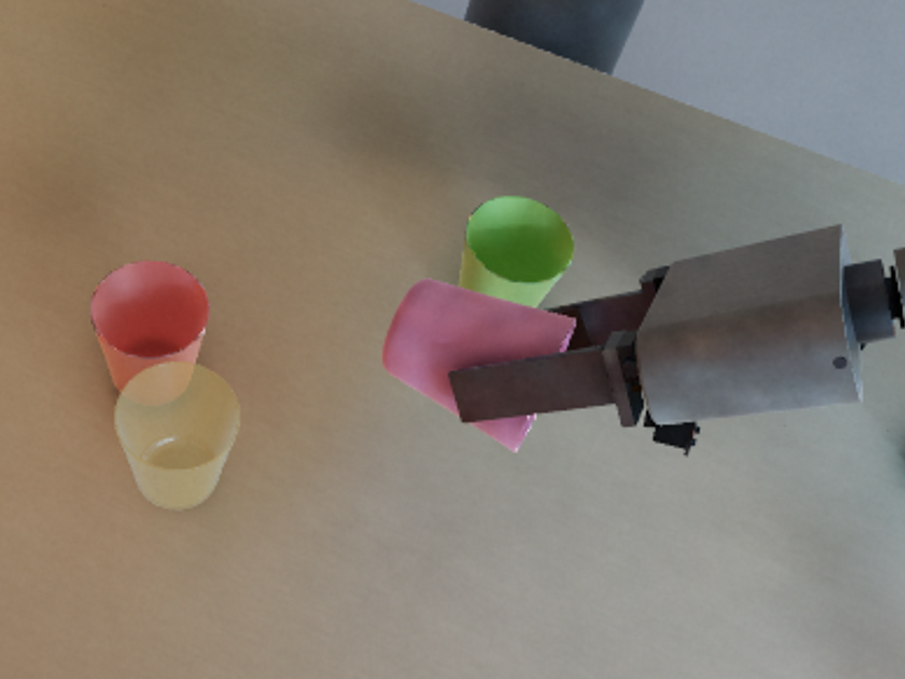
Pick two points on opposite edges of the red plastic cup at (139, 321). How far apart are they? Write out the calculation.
Real size ~ 7.6 cm
Edge pixels: (98, 337), (207, 296)
Size in the image = sqrt((207 - 98)**2 + (337 - 296)**2) = 116 px
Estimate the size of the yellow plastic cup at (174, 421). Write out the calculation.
Real size ~ 9.3 cm
Edge pixels: (144, 496), (199, 364)
Size in the image = sqrt((199 - 144)**2 + (496 - 364)**2) = 143 px
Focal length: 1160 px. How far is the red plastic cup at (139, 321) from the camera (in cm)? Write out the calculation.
Depth = focal length * real size / size in the image = 1160 * 7.6 / 116 = 76.0 cm
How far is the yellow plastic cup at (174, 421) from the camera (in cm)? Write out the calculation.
Depth = focal length * real size / size in the image = 1160 * 9.3 / 143 = 75.4 cm
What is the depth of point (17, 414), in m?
0.779
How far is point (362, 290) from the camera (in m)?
0.858
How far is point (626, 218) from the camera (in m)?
0.918
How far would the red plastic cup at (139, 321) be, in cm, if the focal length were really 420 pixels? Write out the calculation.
Depth = focal length * real size / size in the image = 420 * 7.6 / 116 = 27.5 cm
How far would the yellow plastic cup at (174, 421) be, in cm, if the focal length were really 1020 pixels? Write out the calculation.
Depth = focal length * real size / size in the image = 1020 * 9.3 / 143 = 66.3 cm
